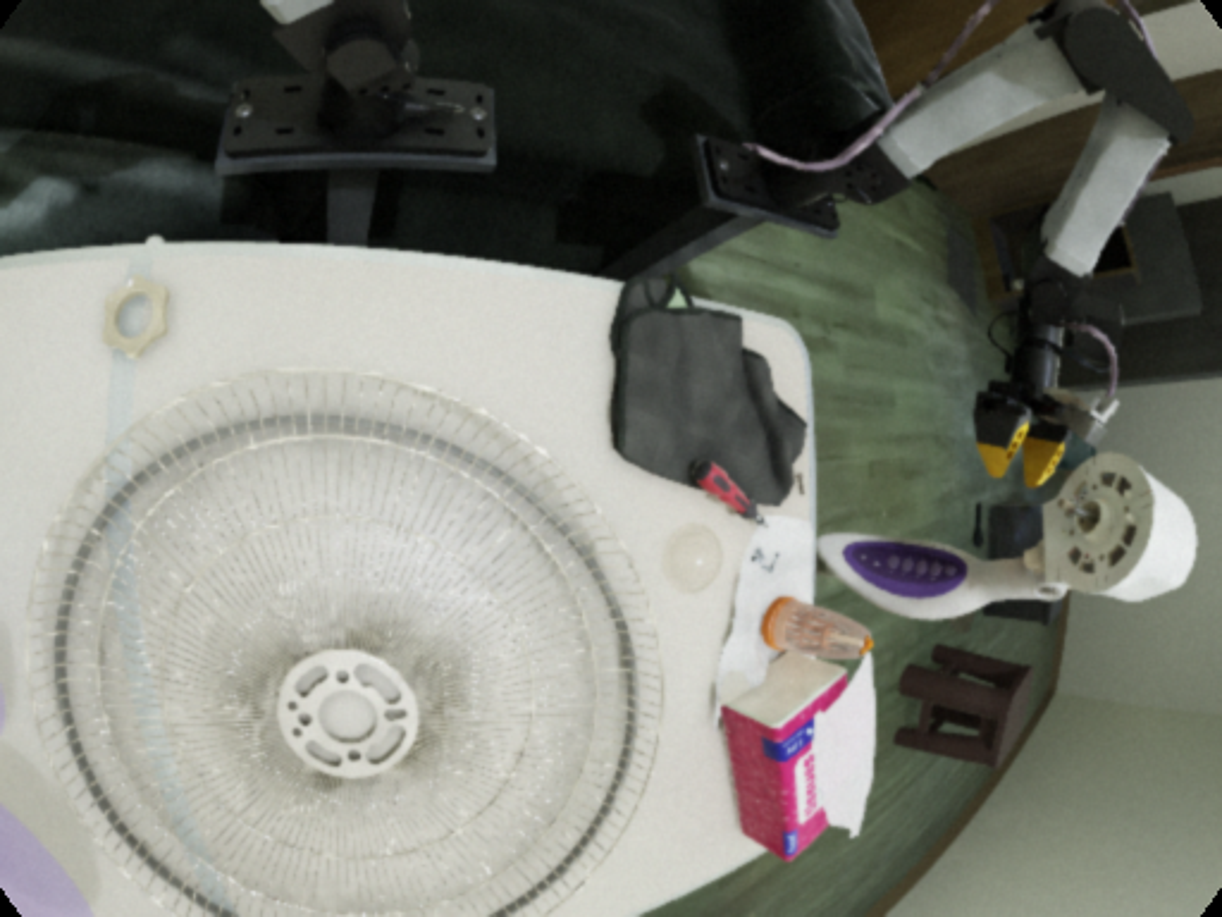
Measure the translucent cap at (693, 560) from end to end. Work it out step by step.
Actual span ~ 5.7 cm
Edge pixels: (693, 523), (693, 594)
Apparent span = 594 - 523 = 71 px
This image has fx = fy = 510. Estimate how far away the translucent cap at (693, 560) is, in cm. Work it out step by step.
Depth = focal length * actual span / apparent span = 510 * 5.7 / 71 = 40.9 cm
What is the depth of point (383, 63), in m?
0.19
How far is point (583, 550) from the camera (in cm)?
36.5
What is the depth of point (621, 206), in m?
0.72
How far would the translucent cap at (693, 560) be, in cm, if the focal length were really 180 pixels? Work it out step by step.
Depth = focal length * actual span / apparent span = 180 * 5.7 / 71 = 14.5 cm
